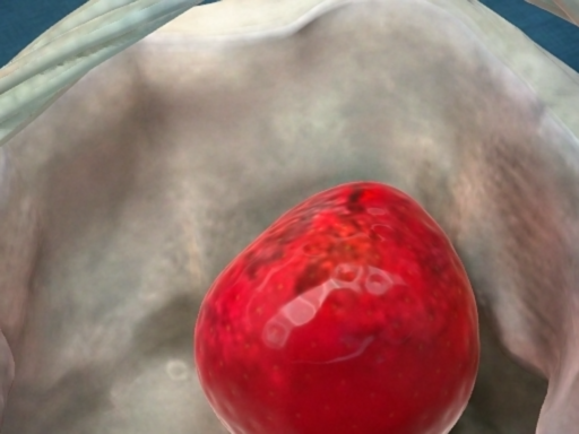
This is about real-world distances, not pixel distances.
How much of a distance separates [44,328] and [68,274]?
0.056ft

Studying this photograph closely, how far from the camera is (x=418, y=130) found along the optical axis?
1.669 feet

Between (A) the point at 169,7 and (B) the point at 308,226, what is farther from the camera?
(B) the point at 308,226

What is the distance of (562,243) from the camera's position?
477mm

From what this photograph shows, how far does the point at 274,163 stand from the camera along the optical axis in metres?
0.523

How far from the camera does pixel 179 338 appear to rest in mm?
539

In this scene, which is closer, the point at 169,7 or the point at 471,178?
the point at 169,7

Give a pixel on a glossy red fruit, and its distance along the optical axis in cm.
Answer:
(304, 320), 45.9 cm

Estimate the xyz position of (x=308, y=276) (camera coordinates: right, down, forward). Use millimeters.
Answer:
(5, 15, 463)

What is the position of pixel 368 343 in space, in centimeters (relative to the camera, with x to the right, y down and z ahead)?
(2.0, 3.2, 45.8)

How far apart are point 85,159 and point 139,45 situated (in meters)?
0.035

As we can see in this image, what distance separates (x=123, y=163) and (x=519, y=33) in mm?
114

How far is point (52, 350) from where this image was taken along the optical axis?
502 millimetres

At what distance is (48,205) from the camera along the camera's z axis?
1.605 feet

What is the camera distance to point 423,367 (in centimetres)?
46.5

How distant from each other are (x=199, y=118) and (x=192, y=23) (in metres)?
0.027

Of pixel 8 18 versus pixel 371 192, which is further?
pixel 8 18

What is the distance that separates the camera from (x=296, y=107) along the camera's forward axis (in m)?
0.515
